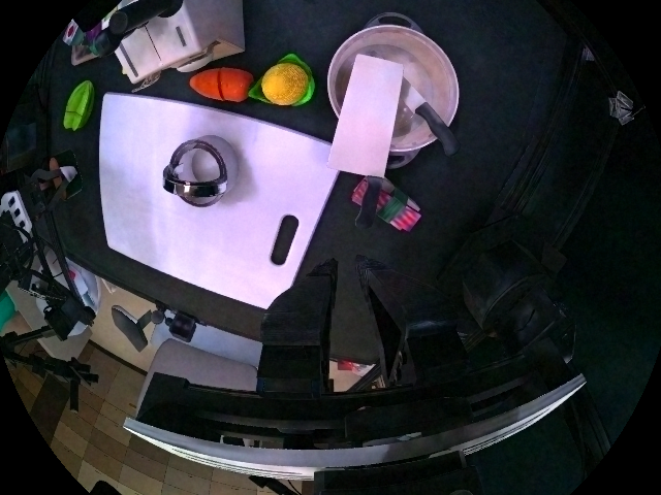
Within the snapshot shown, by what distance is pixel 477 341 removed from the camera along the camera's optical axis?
0.435m

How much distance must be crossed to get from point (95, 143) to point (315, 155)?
1.165ft

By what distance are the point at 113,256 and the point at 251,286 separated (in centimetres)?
30.9

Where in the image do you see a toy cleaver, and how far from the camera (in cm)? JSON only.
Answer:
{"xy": [382, 84], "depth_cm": 15.8}

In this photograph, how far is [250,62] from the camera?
189 millimetres

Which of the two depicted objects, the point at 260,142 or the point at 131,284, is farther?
the point at 131,284

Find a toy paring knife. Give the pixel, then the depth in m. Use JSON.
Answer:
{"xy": [407, 92], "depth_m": 0.177}

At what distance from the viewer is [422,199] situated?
27.8 centimetres

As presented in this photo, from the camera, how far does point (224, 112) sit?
8.40 inches

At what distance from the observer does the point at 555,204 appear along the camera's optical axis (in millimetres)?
270

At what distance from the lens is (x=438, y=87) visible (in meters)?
0.181

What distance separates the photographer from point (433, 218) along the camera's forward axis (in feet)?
0.956

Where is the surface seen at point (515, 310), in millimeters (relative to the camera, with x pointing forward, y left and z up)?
(240, -246, -84)

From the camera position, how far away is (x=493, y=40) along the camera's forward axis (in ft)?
0.514

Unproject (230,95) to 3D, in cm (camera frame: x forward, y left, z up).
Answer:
(18.5, 9.7, 14.9)

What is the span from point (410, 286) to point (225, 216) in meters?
0.260

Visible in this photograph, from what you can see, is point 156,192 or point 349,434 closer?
point 349,434

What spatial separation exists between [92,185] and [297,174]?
0.370m
